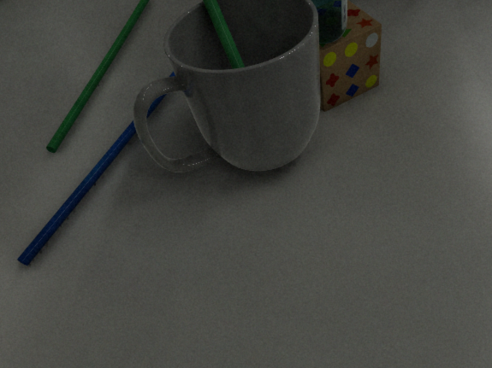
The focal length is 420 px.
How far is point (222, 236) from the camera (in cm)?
28.2
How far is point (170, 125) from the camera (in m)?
0.356
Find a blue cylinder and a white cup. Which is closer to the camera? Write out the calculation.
Blue cylinder: at (35, 248), depth ≈ 29.1 cm
White cup: at (277, 118), depth ≈ 25.0 cm
Compare the depths: 25.0 < 29.1
Closer: white cup
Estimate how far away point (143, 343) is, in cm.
24.6
